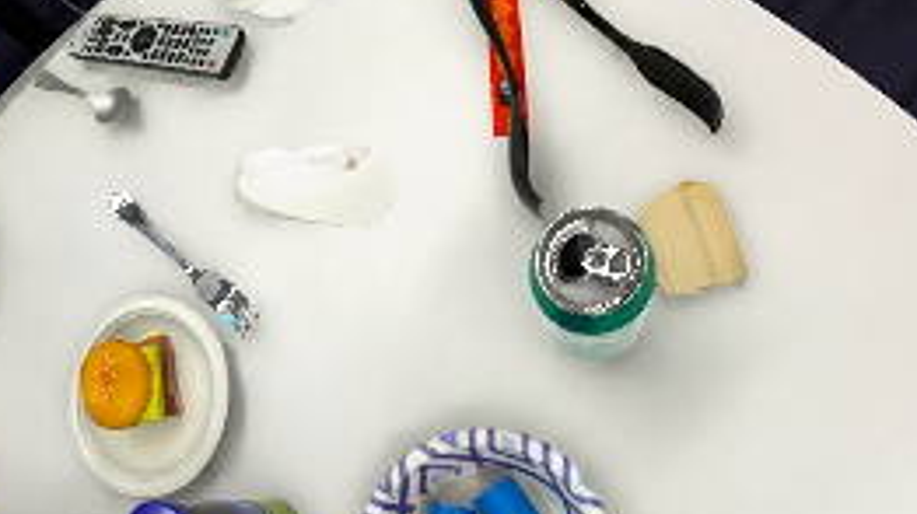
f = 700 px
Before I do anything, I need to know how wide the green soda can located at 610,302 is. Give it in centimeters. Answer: That'd be about 6.1 centimetres.
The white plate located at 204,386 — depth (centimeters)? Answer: Somewhere near 49.0 centimetres.
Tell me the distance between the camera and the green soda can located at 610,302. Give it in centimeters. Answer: About 31.6 centimetres from the camera.
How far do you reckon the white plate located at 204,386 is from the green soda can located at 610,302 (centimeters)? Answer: Around 30.8 centimetres, point to point.
